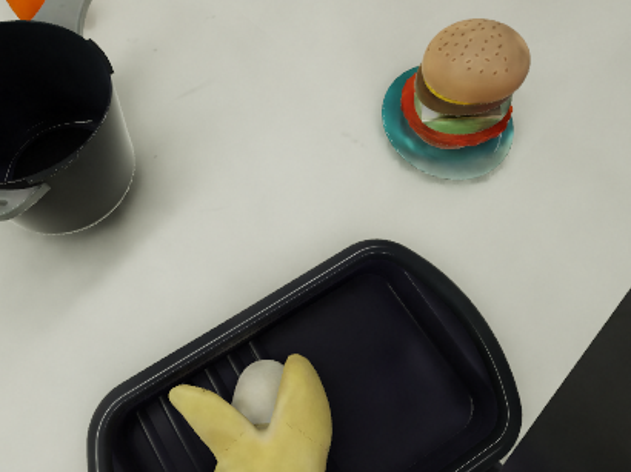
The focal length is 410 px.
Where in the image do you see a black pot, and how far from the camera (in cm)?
[59,120], 30.9 cm

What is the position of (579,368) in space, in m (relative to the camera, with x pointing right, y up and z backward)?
(0.671, -0.351, -1.140)

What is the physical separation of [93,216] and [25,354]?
0.345 feet

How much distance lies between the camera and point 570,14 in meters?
0.423

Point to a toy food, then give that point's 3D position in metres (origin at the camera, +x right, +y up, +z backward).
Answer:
[476,123], at (0.108, 0.076, -0.318)

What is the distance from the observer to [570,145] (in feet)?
1.215

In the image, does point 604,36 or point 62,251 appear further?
point 604,36

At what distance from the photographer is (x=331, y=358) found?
0.274 meters

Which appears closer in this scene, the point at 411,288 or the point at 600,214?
the point at 411,288

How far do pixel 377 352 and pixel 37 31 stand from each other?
301mm

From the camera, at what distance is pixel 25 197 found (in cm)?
20.5

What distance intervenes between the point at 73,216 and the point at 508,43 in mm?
300

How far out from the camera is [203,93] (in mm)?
342

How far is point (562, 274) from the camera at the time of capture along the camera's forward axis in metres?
0.326

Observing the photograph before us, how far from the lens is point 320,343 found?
0.277 m

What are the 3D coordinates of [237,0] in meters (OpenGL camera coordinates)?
(-0.072, 0.205, -0.382)

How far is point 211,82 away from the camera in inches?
13.64

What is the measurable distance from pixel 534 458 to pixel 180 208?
1124 mm

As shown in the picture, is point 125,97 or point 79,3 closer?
point 79,3
